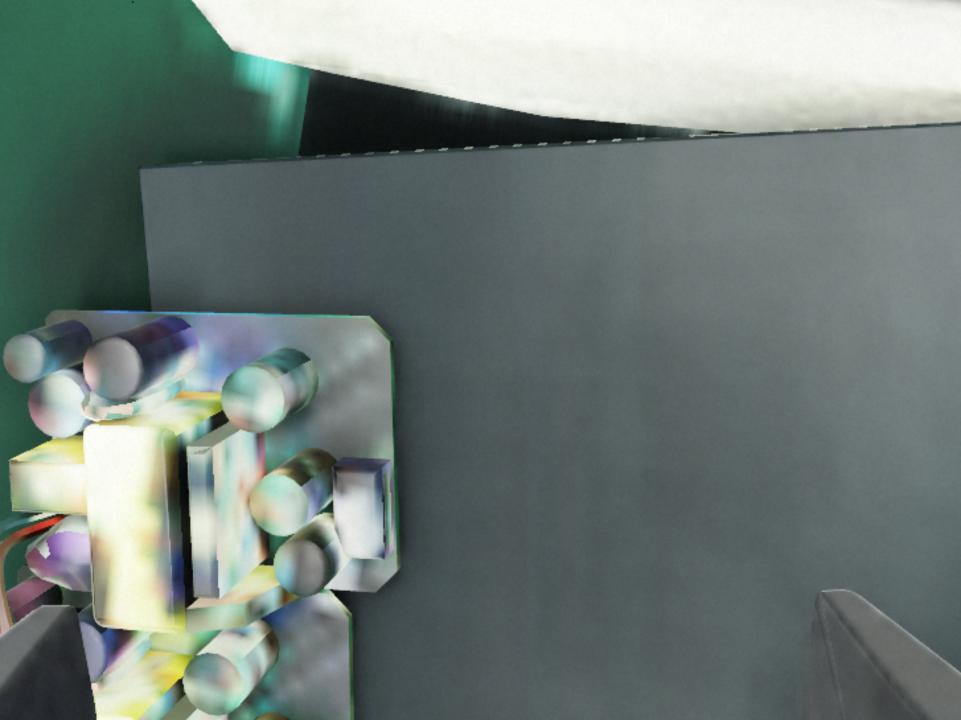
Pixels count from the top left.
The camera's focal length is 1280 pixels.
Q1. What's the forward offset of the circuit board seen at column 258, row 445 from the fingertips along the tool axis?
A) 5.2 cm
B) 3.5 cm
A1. A

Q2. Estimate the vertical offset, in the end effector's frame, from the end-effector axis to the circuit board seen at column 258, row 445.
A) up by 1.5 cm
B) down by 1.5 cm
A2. B

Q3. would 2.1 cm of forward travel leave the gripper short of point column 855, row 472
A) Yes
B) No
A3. A

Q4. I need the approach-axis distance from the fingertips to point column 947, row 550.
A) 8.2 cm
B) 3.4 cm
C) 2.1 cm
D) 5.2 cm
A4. B

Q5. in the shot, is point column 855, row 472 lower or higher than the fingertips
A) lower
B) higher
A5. B

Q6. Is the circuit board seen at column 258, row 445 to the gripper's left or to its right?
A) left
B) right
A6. A

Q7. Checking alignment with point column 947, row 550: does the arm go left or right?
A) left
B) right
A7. B

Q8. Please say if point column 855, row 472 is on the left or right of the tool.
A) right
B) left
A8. A

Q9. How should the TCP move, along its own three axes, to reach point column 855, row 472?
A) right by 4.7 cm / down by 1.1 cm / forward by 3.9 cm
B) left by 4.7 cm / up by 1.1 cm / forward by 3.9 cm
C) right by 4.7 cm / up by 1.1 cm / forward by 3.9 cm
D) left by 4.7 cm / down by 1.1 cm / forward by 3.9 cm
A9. A

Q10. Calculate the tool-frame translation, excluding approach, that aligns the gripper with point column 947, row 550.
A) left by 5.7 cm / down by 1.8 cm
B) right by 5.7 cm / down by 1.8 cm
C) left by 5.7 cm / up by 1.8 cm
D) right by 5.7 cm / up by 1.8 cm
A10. B

